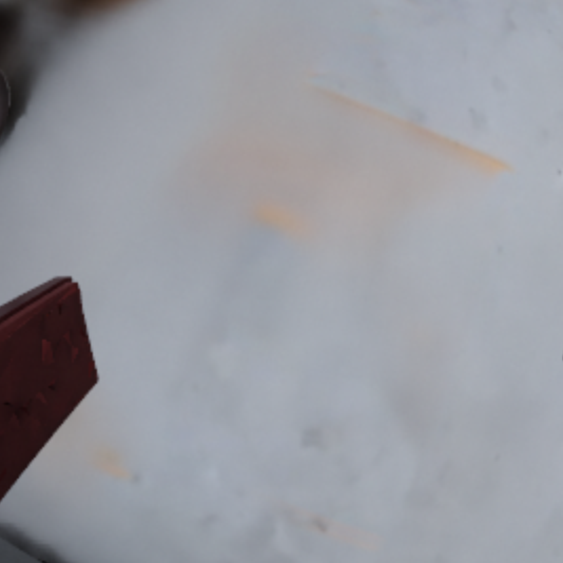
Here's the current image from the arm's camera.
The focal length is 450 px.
Relative to my gripper, is the surface at (x=256, y=220) on the left or the right? Left
Would you need to slide right to line up with the surface at (x=256, y=182)? True or false? False
How far is the surface at (x=327, y=169) displaced vertically from the end effector's aim, in the end effector frame? Up by 0.5 cm
